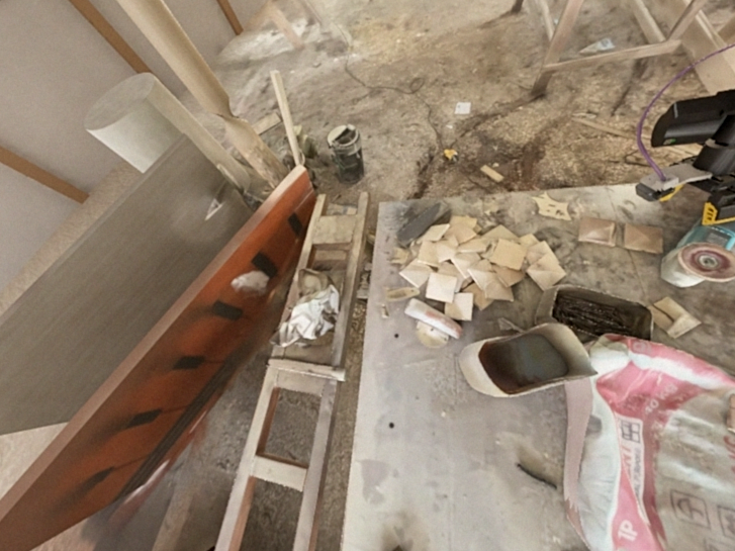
i need the depth for the teal angle grinder at <710, 246>
Answer: 51.1 centimeters
Which one is less deep in the scene, the point at <122, 450> or the point at <674, 477>?
Answer: the point at <674, 477>
depth of the point at <210, 357>
Answer: 112.6 centimeters
Give an estimate of the distance between the point at <227, 352> and the teal angle grinder at <710, 246>.
Answer: 163.9 centimeters
